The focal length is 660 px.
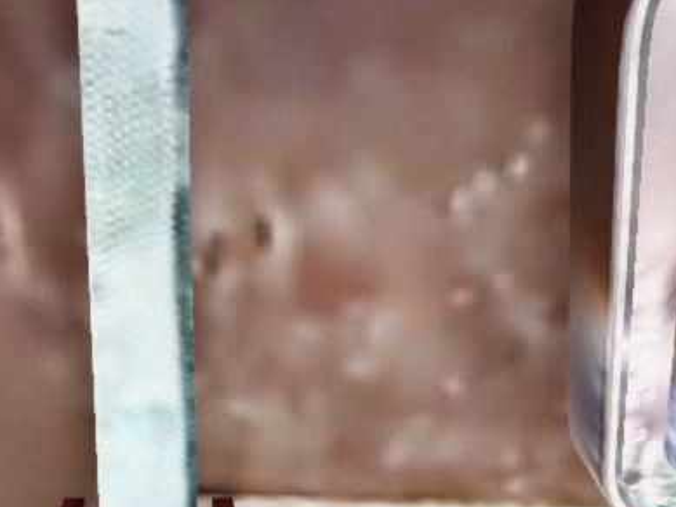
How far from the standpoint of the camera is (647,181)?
0.302 feet

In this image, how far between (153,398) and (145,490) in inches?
0.81

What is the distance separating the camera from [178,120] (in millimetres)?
90

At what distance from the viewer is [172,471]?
11.8cm

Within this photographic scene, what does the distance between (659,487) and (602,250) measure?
5.4cm

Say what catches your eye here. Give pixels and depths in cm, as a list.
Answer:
- flat strip (120, 228): 9.5 cm

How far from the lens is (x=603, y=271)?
96 millimetres

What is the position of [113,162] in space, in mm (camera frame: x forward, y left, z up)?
(90, 33, 13)

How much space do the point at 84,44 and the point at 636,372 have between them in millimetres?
93

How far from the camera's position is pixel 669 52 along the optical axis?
83 millimetres

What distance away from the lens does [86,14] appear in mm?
81

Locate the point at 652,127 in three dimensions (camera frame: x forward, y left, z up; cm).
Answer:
(8.8, -3.6, 1.6)

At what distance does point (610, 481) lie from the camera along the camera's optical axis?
0.12 meters

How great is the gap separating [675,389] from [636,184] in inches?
1.58

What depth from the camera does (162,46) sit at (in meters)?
0.09
